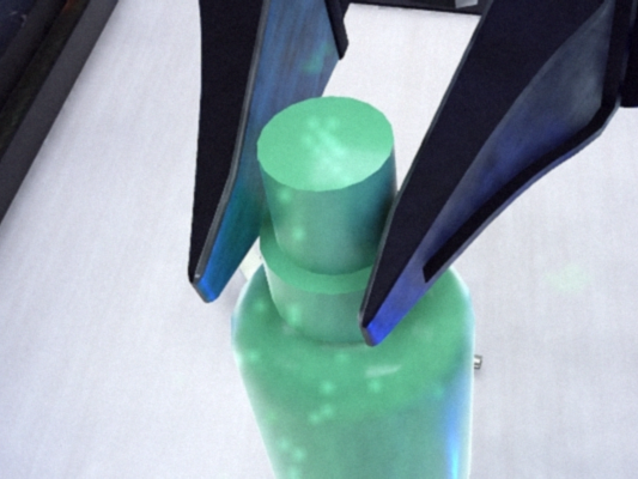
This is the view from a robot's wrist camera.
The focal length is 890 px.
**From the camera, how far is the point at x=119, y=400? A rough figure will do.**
0.34 m

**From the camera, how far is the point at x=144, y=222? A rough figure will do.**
0.40 m

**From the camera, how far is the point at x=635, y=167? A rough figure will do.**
0.42 m

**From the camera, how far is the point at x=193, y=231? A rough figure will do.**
0.14 m

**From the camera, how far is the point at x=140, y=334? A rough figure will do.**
0.36 m

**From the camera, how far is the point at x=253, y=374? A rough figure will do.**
0.16 m

